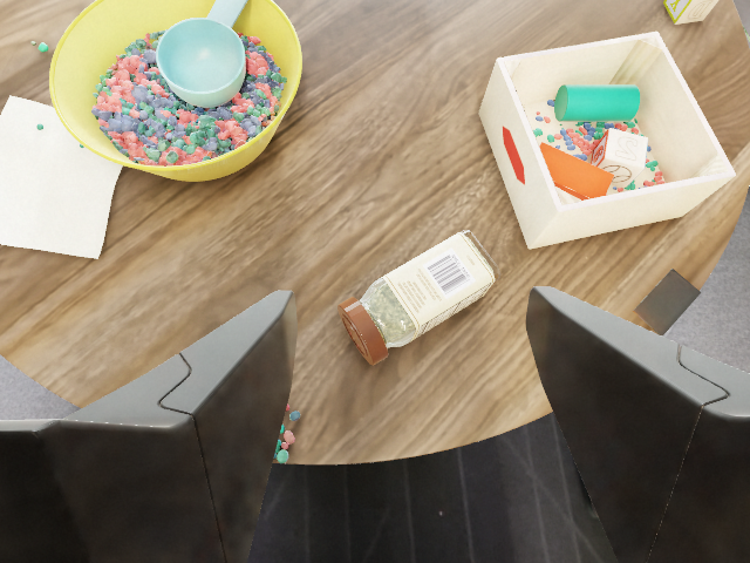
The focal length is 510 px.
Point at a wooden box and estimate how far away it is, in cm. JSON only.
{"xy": [540, 80], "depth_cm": 40.6}
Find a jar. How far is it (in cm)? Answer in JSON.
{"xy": [443, 270], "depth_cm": 33.7}
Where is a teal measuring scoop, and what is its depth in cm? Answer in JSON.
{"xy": [193, 60], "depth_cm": 39.1}
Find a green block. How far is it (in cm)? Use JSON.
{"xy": [615, 102], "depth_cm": 40.4}
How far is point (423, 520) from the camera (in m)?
1.280
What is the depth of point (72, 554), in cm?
4.2
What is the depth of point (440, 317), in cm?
33.9
